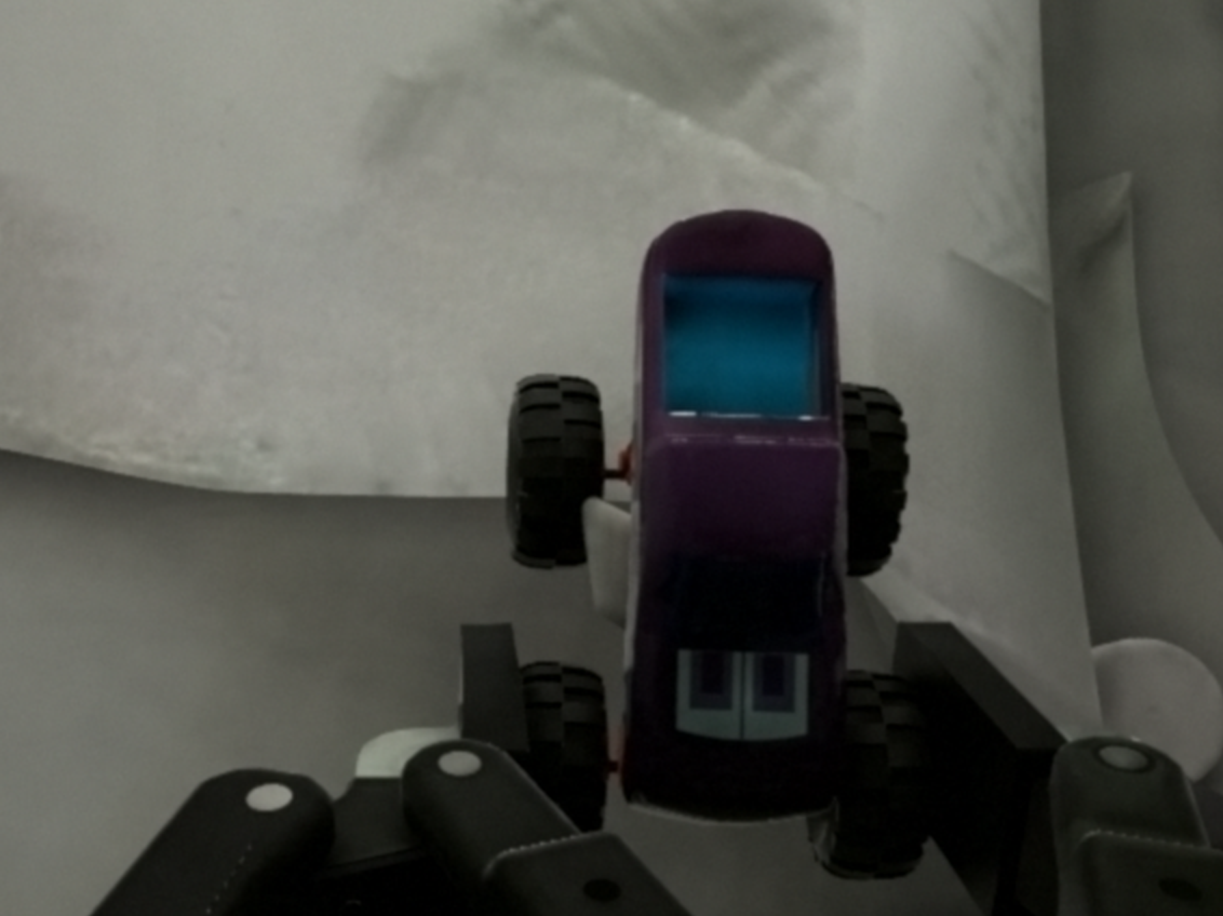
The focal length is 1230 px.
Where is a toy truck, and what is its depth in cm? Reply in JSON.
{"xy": [733, 508], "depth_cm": 13.4}
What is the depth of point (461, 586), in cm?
23.6
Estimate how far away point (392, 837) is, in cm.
11.9
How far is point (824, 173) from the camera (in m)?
0.223
